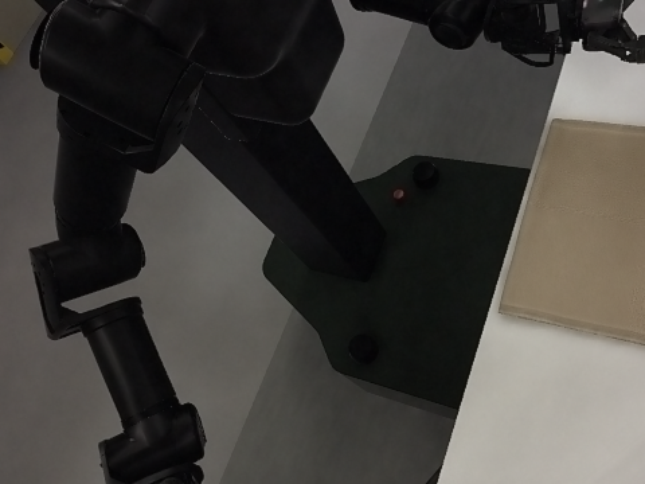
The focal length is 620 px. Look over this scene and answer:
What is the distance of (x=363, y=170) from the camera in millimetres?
2072

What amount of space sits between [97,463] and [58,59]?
67.21 inches

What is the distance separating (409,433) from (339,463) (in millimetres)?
208

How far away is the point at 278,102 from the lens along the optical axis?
820 mm

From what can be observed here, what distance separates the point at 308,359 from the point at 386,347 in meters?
0.470

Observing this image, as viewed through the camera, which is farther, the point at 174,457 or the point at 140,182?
the point at 140,182

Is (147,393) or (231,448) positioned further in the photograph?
(231,448)

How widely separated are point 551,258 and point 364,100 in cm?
145.1

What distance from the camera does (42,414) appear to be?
212.8cm

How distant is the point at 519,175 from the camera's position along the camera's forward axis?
1481mm

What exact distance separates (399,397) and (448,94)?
109.3 cm

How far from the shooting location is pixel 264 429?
70.72 inches

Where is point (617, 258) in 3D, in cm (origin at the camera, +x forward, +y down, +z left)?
(83.7, 2.3, -40.8)

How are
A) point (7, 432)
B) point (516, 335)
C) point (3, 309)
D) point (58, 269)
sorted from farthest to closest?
point (3, 309), point (7, 432), point (516, 335), point (58, 269)

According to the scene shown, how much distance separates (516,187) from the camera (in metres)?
1.469

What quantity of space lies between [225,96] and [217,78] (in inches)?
1.54

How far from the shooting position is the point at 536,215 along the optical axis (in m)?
0.902

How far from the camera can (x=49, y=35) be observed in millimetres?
550

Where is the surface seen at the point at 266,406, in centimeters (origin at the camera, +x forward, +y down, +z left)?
(182.5, 48.4, 16.3)

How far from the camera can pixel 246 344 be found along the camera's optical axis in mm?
1944

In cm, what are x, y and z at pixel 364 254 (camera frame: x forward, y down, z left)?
(147.0, 3.0, -10.2)

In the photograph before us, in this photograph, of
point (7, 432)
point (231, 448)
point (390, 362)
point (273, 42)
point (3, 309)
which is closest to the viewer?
point (273, 42)

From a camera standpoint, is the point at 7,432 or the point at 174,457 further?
the point at 7,432
